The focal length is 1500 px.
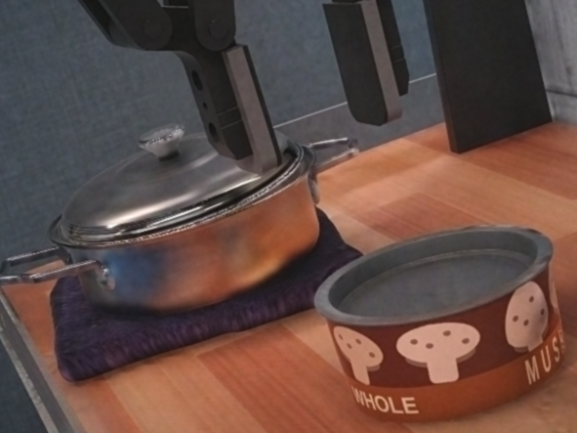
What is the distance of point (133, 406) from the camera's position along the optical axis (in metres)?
0.463

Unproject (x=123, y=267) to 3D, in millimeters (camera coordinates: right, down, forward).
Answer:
(-54, 17, 495)

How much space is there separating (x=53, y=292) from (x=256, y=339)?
110 mm

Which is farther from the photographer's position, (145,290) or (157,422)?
(145,290)

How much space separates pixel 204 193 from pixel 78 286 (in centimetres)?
9.6

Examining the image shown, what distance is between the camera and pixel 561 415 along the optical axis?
37.8cm

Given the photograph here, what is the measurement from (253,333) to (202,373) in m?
0.029

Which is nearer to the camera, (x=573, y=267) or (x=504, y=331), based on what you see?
(x=504, y=331)

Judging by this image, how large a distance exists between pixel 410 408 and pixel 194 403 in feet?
0.273

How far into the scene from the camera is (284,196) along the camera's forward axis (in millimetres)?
503

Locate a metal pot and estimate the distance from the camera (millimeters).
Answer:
(285,213), 503 millimeters

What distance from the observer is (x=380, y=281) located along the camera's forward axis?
1.422 ft

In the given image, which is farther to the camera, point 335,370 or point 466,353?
point 335,370

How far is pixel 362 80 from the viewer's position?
1.469 ft

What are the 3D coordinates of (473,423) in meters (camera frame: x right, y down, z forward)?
(0.048, 0.054, 0.388)

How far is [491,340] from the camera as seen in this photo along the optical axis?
0.386m

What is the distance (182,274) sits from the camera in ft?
1.609

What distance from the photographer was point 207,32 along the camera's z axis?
0.415 metres
